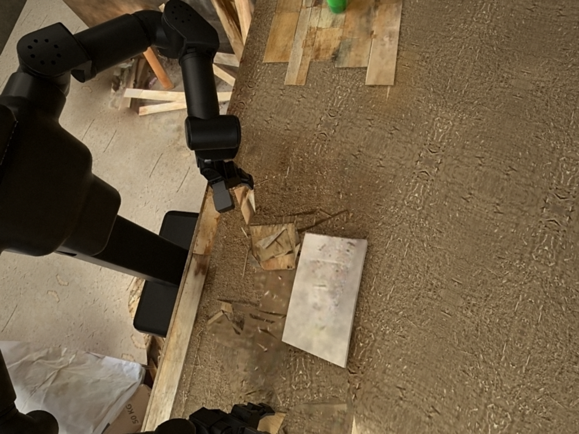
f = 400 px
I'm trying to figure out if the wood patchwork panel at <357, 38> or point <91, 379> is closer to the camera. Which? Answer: the wood patchwork panel at <357, 38>
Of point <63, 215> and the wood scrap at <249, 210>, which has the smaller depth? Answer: point <63, 215>
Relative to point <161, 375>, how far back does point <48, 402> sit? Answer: 1.0 feet
